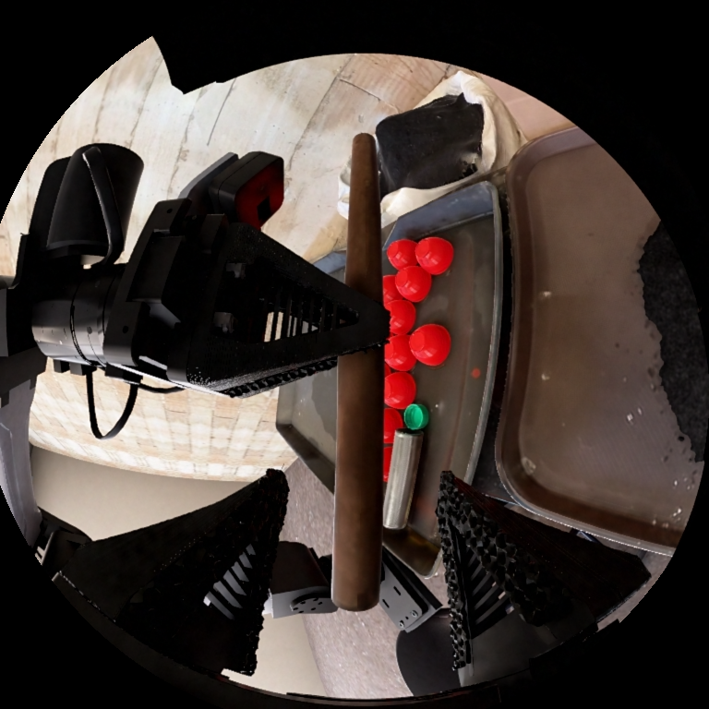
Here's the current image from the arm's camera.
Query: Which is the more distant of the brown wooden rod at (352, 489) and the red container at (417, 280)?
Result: As for the brown wooden rod at (352, 489) and the red container at (417, 280), the farther away is the red container.
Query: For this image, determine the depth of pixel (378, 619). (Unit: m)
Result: The camera is separated from pixel (378, 619) by 0.713m.
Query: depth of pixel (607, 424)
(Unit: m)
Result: The depth of pixel (607, 424) is 0.107m.
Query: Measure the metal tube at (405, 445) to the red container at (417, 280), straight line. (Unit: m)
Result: Measured in 3D, the distance from the metal tube at (405, 445) to the red container at (417, 280) is 0.168m.
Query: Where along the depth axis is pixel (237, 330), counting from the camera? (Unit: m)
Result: The z-distance from the camera to pixel (237, 330) is 0.089m.
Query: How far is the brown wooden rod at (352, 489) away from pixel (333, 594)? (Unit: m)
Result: Straight-line distance, the brown wooden rod at (352, 489) to pixel (333, 594): 0.061m.
